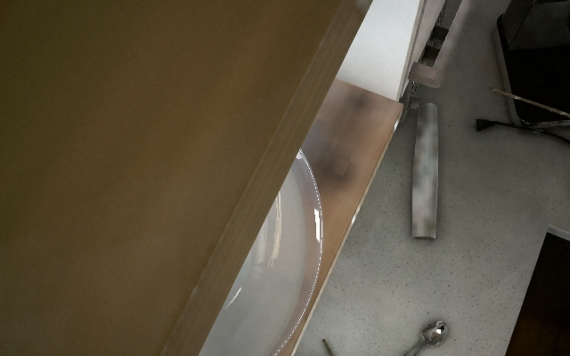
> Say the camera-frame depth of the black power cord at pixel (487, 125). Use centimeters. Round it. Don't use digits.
one hundred five centimetres
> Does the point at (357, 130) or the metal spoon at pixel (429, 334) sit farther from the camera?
the metal spoon at pixel (429, 334)
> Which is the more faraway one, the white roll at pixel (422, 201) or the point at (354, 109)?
the white roll at pixel (422, 201)
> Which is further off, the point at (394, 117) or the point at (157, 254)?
the point at (394, 117)
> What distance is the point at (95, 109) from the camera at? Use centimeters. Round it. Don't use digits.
fourteen centimetres
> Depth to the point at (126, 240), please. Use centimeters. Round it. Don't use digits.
thirteen centimetres
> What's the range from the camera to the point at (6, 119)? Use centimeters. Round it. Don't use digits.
fourteen centimetres
